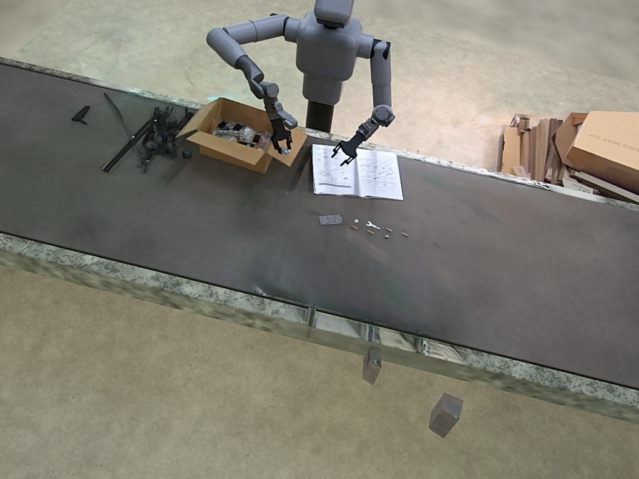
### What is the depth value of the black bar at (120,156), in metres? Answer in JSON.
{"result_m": 2.54}

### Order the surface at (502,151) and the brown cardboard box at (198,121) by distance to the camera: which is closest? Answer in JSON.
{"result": "brown cardboard box at (198,121)"}

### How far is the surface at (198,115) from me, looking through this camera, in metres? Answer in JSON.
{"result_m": 2.65}

